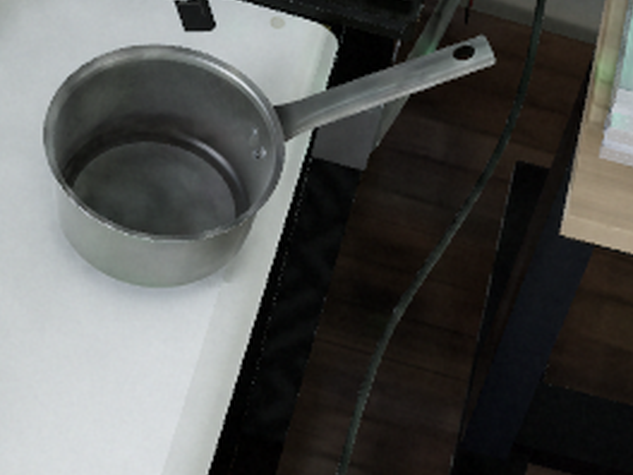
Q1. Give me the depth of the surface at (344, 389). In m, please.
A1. 2.84

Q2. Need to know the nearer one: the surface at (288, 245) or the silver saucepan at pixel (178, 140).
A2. silver saucepan at pixel (178, 140)

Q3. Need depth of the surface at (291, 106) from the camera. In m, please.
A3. 1.79

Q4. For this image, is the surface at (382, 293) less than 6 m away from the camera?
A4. yes

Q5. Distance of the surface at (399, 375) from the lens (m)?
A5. 2.86

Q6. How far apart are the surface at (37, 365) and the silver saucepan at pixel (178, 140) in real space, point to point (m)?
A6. 0.20

